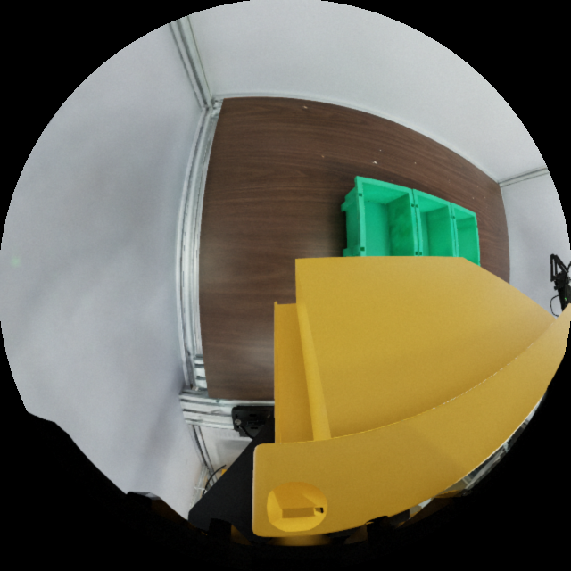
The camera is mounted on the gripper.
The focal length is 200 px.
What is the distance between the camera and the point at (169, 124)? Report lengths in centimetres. The depth is 24.6 cm.
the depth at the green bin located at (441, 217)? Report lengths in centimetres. It's about 32.3 cm away.
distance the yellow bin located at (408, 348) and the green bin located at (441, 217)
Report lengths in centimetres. That's roughly 46.1 cm.
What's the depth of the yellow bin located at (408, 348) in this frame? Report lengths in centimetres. About 3.2 cm.
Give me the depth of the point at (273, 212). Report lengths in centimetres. I'd say 34.5 cm.
